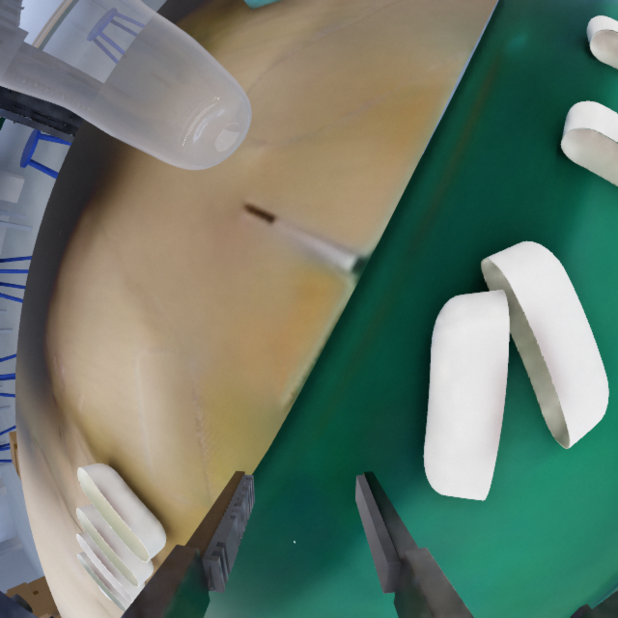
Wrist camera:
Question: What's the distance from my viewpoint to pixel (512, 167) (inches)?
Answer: 5.6 in

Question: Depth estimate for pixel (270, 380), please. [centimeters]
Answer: 17.5 cm

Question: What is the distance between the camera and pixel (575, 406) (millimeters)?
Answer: 101 mm

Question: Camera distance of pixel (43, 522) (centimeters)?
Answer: 39.1 cm

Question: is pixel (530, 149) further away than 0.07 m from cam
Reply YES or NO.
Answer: YES

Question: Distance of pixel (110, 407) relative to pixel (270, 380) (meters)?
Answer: 0.182 m

